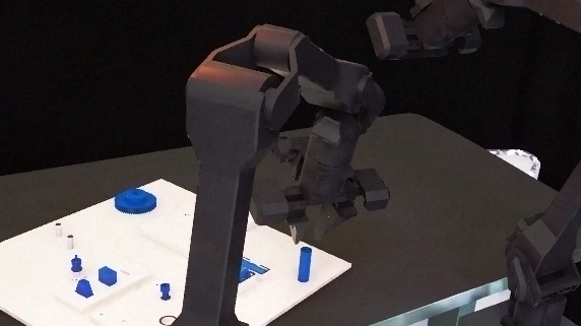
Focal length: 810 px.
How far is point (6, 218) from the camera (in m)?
1.18
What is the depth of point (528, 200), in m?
1.47
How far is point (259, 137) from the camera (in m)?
0.68
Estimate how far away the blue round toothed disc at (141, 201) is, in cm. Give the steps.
Physical size: about 6.0 cm
Opposite edges: (115, 201), (156, 201)
Size in pixels = 156 - 115 = 41 px
Depth = focal length * physical size / size in pixels = 810 * 6.0 / 41 = 118.5 cm
